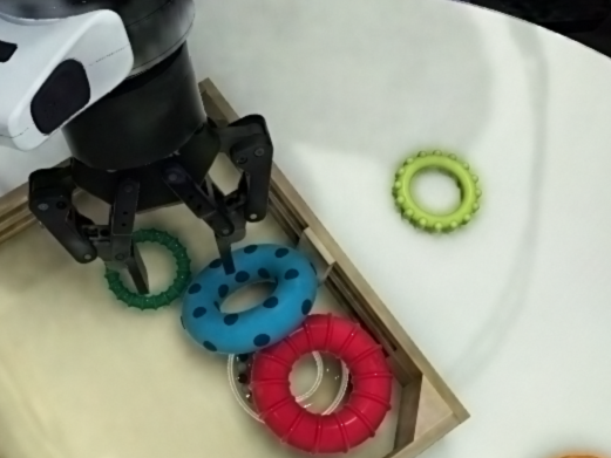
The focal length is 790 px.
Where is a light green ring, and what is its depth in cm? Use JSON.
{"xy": [412, 169], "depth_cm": 61.2}
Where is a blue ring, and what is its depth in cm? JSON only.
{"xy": [198, 301], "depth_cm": 53.8}
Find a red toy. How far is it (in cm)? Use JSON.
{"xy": [358, 344], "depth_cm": 52.3}
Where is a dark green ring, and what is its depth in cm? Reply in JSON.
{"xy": [178, 286], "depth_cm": 57.2}
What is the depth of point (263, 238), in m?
0.598
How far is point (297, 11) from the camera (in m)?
0.668
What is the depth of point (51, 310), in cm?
57.4
